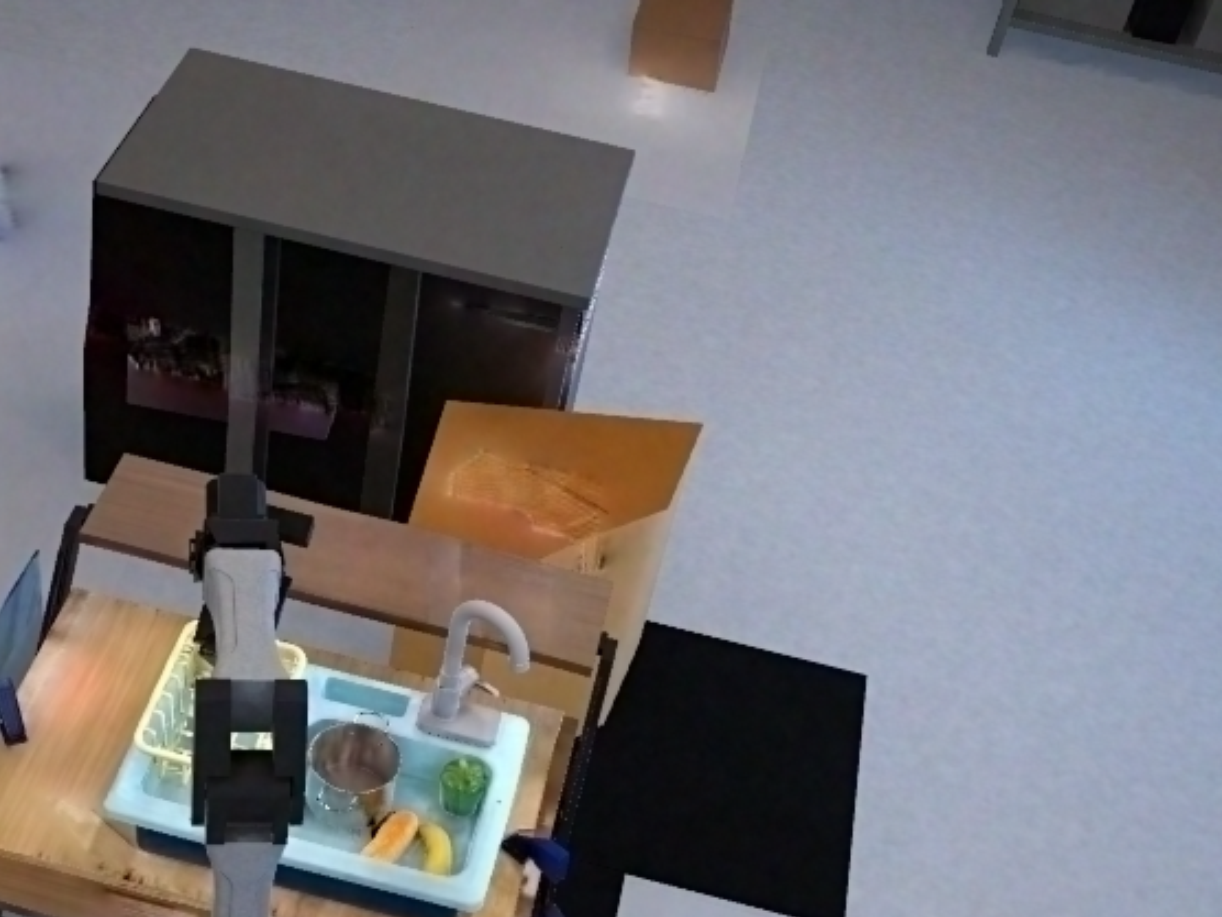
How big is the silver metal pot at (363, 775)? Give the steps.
Real size ≈ 12.3 cm
Edges: (350, 828), (357, 712)
Apparent size = sqrt((357 - 350)^2 + (828 - 712)^2) = 116 px
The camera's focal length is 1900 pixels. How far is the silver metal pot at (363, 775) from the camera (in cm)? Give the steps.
Distance = focal length * real size / apparent size = 1900 * 12.3 / 116 = 201.5 cm
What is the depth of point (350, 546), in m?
2.16
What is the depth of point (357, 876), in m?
1.83
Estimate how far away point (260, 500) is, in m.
1.78
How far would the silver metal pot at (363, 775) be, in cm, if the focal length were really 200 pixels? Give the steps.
Distance = focal length * real size / apparent size = 200 * 12.3 / 116 = 21.2 cm
